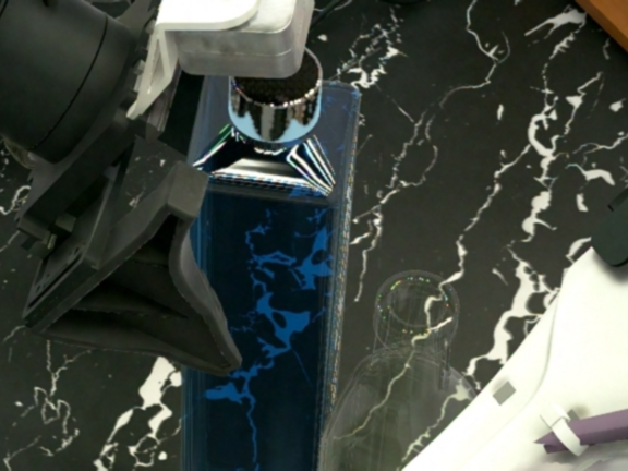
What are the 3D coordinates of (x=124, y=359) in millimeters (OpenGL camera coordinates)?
(-89, -58, -1223)

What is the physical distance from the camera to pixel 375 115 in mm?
1325

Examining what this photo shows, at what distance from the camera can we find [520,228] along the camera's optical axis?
128.3cm

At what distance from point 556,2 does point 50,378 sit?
0.357 metres

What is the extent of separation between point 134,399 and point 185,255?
301 millimetres

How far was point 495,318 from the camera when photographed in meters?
1.247

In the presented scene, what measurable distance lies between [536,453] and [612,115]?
75.9cm

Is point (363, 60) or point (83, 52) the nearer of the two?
point (83, 52)

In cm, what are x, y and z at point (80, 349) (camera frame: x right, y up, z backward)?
(-11.0, -5.4, -122.5)

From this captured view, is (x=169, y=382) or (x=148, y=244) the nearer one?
(x=148, y=244)

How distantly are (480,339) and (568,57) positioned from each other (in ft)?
0.631

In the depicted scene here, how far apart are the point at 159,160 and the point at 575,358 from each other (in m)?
0.725

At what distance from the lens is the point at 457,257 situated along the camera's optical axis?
1270 millimetres

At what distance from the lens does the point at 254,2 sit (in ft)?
2.816

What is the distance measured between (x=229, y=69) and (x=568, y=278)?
0.294m

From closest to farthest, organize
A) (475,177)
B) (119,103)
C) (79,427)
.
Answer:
(119,103) < (79,427) < (475,177)

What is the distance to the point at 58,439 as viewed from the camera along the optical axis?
119.2 cm

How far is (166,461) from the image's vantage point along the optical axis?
1188 mm

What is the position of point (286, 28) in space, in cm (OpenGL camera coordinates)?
(-0.9, 6.8, -85.7)

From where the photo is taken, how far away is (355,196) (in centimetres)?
129.1

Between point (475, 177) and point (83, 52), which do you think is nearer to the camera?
point (83, 52)

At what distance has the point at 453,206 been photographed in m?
1.290

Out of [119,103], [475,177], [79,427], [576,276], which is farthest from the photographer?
[475,177]
